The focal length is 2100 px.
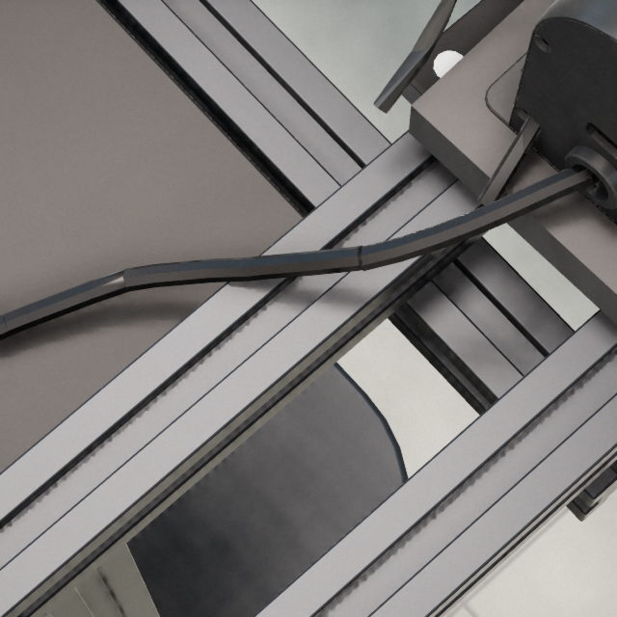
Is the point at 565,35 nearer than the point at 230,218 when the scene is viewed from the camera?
Yes

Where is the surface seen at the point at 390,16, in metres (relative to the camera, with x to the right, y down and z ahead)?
(0.057, -0.200, 1.439)

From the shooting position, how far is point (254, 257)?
0.554 meters

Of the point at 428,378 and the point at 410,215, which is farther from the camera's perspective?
the point at 428,378

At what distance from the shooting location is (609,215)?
0.533 m

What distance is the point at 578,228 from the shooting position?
0.534 meters

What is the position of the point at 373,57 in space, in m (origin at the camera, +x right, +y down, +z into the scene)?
(0.044, -0.171, 1.430)

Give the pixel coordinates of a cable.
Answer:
(246, 264)

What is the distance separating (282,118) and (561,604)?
0.761 m

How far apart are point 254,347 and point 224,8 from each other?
115 mm

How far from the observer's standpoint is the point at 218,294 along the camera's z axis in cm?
56.0

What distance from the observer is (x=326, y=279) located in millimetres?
566

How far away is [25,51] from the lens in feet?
1.995

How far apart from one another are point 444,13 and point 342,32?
91.2 cm

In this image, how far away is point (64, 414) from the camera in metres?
0.575

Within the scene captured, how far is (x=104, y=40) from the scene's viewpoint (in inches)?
23.97

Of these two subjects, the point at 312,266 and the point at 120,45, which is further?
the point at 120,45

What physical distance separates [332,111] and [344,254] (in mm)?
83
